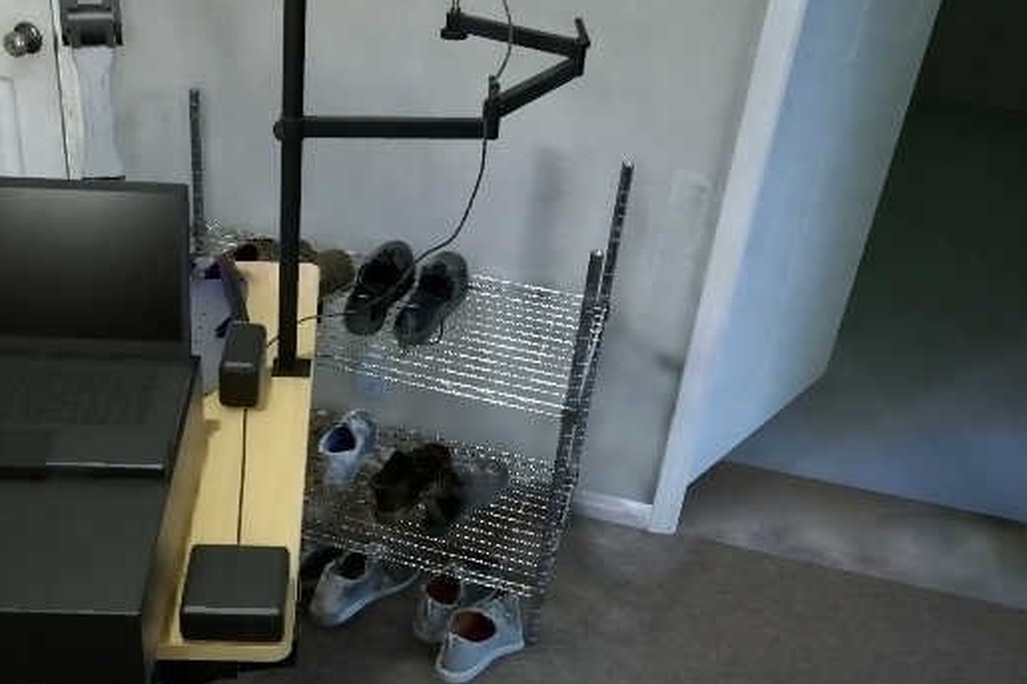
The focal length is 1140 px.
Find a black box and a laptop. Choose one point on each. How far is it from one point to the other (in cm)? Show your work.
Black box: at (232, 589), depth: about 120.0 cm
Laptop: at (112, 252), depth: about 135.6 cm
Difference in the image plane: about 40.2 cm
Depth difference = 135.6 - 120.0 = 15.6 cm
Distance = sqrt(difference in the image plane^2 + depth difference^2) = sqrt(40.2^2 + 15.6^2) = 43.1 cm
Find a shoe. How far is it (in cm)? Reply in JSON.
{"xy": [475, 483], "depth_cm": 236.2}
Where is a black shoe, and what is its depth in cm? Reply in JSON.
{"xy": [419, 322], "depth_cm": 208.0}
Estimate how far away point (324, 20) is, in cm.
221.5
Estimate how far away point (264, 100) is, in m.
2.34
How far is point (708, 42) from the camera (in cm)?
203.3
